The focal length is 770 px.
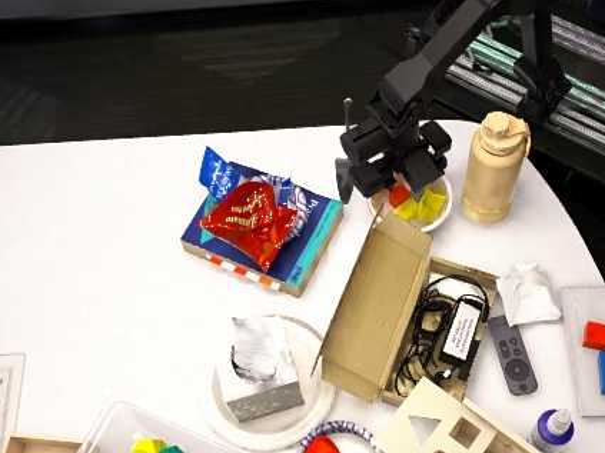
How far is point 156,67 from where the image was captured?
2.69 meters

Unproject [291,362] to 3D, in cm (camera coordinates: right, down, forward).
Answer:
(-1.7, 20.7, 117.2)

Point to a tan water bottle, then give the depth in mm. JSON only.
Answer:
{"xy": [494, 197], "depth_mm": 1320}

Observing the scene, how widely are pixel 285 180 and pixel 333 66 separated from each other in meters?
1.33

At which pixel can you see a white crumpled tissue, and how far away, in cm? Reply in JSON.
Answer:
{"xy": [535, 296], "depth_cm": 131.3}

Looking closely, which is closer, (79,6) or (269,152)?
(269,152)

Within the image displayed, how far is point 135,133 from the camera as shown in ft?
8.40

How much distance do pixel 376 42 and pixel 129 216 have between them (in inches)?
57.38

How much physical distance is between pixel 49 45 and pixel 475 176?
199.5 cm

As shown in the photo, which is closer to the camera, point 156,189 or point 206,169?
point 206,169

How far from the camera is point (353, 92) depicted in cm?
256.5

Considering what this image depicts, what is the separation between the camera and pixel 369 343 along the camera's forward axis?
48.94 inches

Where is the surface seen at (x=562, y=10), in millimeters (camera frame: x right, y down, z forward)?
(562, -466, 1632)

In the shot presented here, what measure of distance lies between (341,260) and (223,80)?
140.3cm

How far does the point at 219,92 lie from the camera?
8.579ft

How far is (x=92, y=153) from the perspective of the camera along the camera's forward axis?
1.57 meters

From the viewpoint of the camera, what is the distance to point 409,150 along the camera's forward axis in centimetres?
126.1

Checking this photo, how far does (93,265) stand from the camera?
1440 mm

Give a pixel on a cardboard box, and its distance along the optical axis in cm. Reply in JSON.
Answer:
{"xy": [374, 310], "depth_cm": 126.3}

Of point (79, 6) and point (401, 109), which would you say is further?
point (79, 6)
